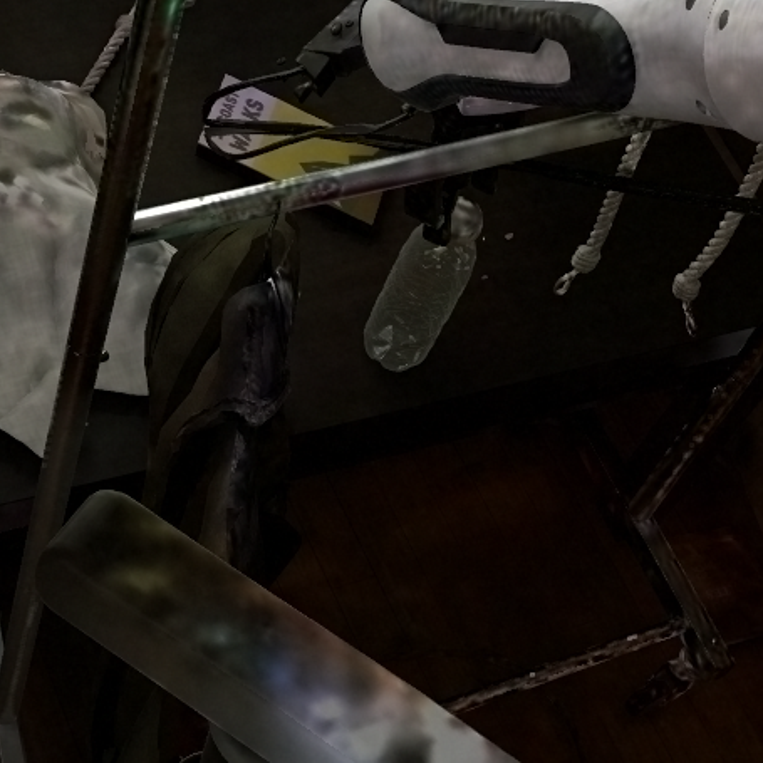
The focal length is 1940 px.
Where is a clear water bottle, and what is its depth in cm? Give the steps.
Location: (406, 311)
Edge pixels: (385, 283), (450, 315)
Size in pixels = √((450 − 385)² + (315 − 283)²) = 72 px
True size ≈ 5.9 cm
Distance from the camera = focal length × true size ÷ size in pixels = 1940 × 5.9 ÷ 72 = 159.0 cm
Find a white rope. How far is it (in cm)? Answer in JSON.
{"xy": [686, 292], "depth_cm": 150.0}
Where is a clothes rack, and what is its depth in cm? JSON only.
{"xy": [116, 205], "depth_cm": 115.1}
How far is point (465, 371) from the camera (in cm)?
168.2
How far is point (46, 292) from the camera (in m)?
1.604
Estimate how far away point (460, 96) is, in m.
1.224
